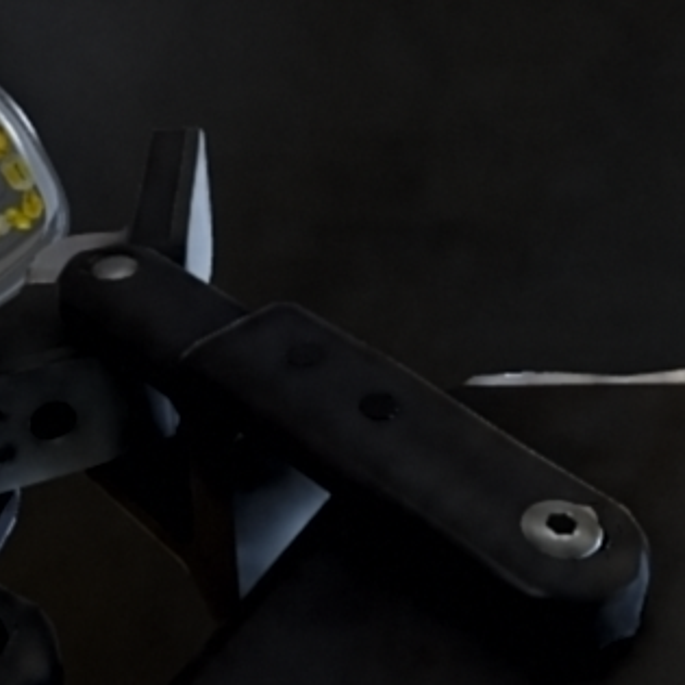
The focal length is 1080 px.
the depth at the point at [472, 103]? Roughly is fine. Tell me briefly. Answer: 0.71 m from the camera.
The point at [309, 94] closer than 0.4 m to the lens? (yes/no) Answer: No.
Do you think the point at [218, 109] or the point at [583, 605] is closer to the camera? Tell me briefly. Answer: The point at [583, 605].
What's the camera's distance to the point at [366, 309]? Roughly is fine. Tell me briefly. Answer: 0.76 m from the camera.
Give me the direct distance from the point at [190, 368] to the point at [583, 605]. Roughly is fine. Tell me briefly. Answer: About 0.04 m apart.
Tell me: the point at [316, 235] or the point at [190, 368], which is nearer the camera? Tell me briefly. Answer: The point at [190, 368].
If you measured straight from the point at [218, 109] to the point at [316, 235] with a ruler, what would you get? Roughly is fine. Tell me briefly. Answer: Best guess: 0.11 m.
